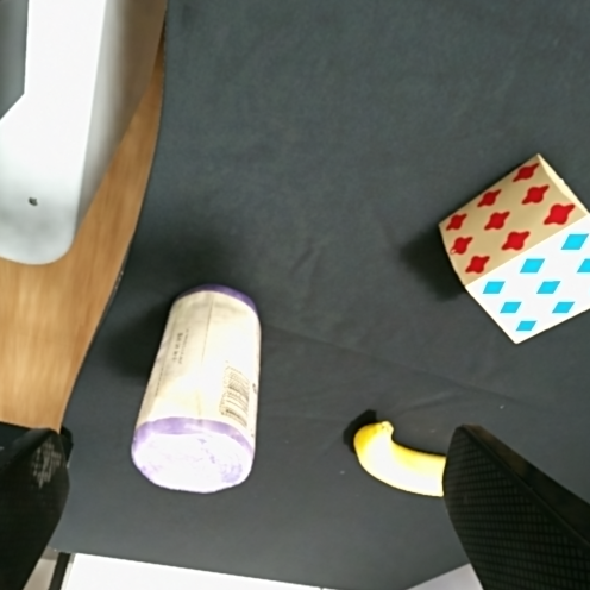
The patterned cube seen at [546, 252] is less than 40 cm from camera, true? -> yes
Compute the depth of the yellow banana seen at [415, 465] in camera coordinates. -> about 42.0 cm
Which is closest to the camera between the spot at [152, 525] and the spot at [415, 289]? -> the spot at [415, 289]
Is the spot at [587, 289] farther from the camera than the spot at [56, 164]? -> no
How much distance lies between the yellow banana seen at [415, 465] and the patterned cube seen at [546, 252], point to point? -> about 26.4 cm
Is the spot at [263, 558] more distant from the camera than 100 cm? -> no
